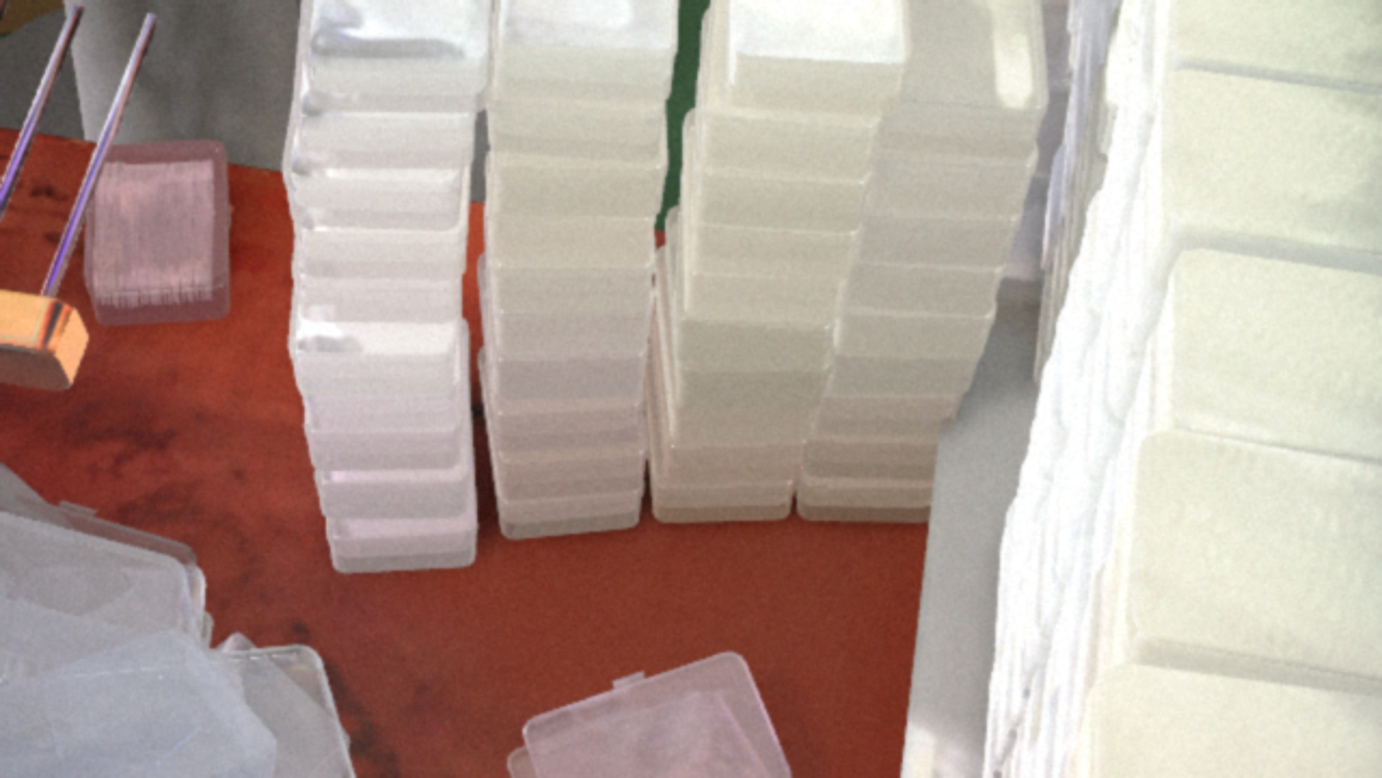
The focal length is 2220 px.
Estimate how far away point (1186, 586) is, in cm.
47.1
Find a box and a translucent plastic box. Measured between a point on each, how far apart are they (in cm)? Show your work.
Box: pixel (430, 135), depth ≈ 71.6 cm
Translucent plastic box: pixel (130, 215), depth ≈ 95.9 cm
Gap across the image ≈ 15.8 cm
Depth gap = 95.9 - 71.6 = 24.3 cm
Distance = √(gap across the image² + depth gap²) = √(15.8² + 24.3²) = 29.0 cm
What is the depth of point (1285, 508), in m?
0.486
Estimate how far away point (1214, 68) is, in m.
0.582
